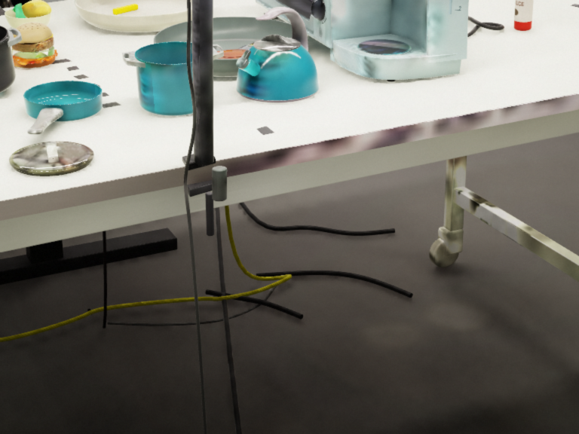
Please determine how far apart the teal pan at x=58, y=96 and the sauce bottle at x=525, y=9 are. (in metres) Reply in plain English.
I get 0.83 m.

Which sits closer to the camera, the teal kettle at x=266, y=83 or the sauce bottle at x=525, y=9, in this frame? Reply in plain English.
Going with the teal kettle.

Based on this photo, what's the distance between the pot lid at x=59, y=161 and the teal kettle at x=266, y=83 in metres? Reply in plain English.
0.37 m

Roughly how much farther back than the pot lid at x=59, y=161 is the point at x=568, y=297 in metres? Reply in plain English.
It's 1.29 m deeper.

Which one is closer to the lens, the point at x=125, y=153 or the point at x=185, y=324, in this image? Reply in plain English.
The point at x=125, y=153 is the nearer one.

